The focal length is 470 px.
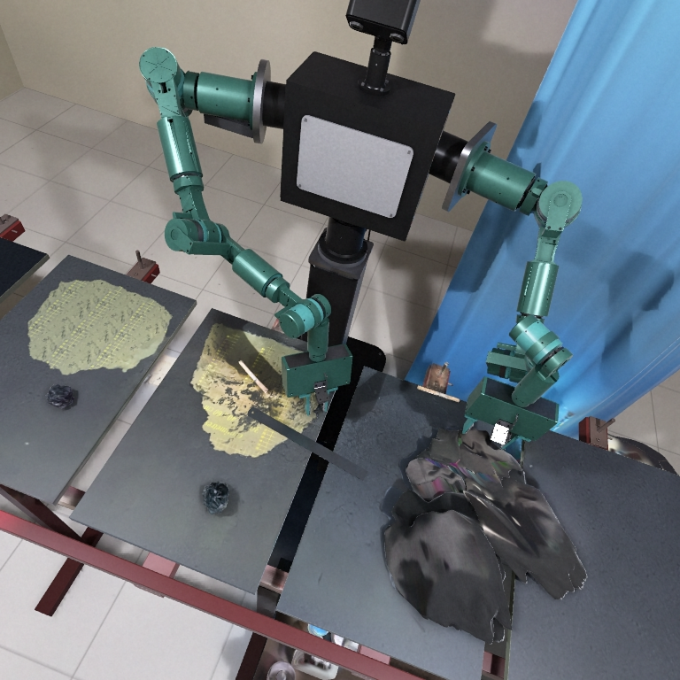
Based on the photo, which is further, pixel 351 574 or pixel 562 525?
pixel 562 525

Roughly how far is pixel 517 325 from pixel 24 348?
1.123m

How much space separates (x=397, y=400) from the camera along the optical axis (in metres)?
1.196

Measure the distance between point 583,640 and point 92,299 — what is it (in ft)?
4.534

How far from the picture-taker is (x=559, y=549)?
983 mm

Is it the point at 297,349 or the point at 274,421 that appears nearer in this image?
the point at 274,421

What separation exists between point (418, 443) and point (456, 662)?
43.9cm

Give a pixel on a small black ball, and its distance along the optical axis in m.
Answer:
(60,396), 1.042 m

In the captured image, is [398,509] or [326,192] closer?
[398,509]

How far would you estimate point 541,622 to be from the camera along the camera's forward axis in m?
0.934

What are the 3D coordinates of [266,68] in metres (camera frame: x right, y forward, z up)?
(-0.153, 0.980, 0.569)

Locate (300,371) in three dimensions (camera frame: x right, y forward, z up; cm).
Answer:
(-8.4, 100.0, -6.7)

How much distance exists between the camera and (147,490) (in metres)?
0.976

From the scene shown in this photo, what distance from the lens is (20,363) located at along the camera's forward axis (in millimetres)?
1111

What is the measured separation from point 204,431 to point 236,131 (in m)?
0.684

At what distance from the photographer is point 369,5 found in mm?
764

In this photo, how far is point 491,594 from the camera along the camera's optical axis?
0.891 meters

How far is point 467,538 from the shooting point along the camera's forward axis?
92.2 centimetres

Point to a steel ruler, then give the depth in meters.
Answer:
(313, 444), 1.089 meters
